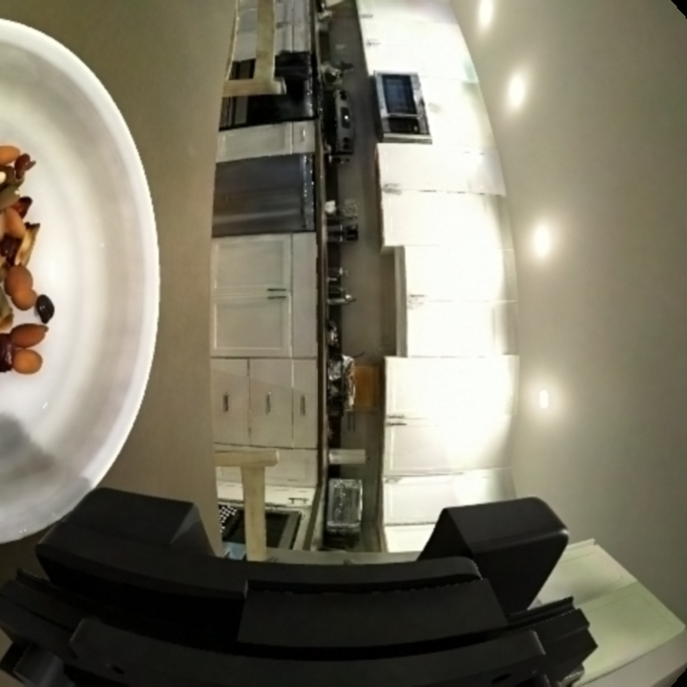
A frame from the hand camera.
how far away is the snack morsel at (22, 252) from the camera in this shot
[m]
roughly 0.115 m
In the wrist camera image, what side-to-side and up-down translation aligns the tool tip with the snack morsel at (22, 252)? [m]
left: 0.126 m and up: 0.140 m
